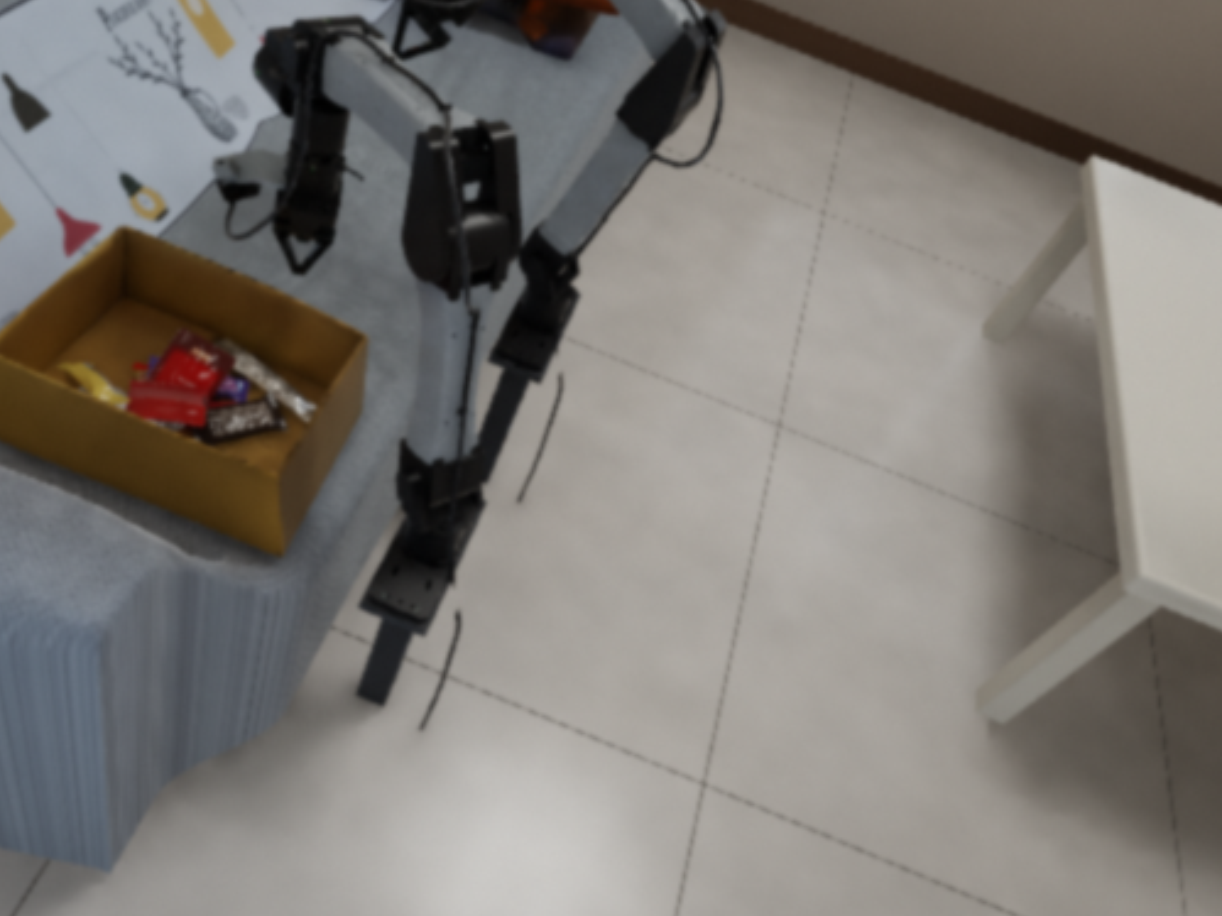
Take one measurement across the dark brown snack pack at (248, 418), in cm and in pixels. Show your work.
Actual size ≈ 10.5 cm
Endpoints: (193, 431), (279, 411)
Size in the image = sqrt((279 - 193)^2 + (431 - 411)^2) = 88 px
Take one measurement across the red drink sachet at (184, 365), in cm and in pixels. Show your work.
Actual size ≈ 6.9 cm
Endpoints: (164, 352), (217, 387)
Size in the image = sqrt((217 - 164)^2 + (387 - 352)^2) = 64 px
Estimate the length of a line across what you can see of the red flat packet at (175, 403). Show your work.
Actual size ≈ 8.3 cm
Endpoints: (127, 397), (205, 407)
Size in the image = sqrt((205 - 127)^2 + (407 - 397)^2) = 79 px
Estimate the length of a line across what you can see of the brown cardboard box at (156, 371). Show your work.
Actual size ≈ 36.2 cm
Endpoints: (20, 314), (342, 449)
Size in the image = sqrt((342 - 20)^2 + (449 - 314)^2) = 349 px
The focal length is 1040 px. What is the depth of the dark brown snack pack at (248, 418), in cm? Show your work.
Depth = focal length * actual size / size in the image = 1040 * 10.5 / 88 = 124.1 cm
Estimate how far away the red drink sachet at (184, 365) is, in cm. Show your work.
Depth = focal length * actual size / size in the image = 1040 * 6.9 / 64 = 112.1 cm
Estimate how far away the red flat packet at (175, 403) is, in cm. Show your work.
Depth = focal length * actual size / size in the image = 1040 * 8.3 / 79 = 109.3 cm
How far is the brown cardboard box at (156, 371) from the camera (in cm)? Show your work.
Depth = focal length * actual size / size in the image = 1040 * 36.2 / 349 = 107.9 cm
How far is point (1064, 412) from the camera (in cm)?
222.2
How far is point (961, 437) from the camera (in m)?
2.091
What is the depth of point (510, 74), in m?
1.883
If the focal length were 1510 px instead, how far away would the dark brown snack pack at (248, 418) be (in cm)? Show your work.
Depth = focal length * actual size / size in the image = 1510 * 10.5 / 88 = 180.2 cm
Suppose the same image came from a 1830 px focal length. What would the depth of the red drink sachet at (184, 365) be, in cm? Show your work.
Depth = focal length * actual size / size in the image = 1830 * 6.9 / 64 = 197.3 cm
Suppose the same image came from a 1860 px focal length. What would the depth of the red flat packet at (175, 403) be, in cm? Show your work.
Depth = focal length * actual size / size in the image = 1860 * 8.3 / 79 = 195.4 cm
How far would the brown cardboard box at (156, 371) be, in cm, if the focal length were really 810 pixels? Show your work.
Depth = focal length * actual size / size in the image = 810 * 36.2 / 349 = 84.0 cm
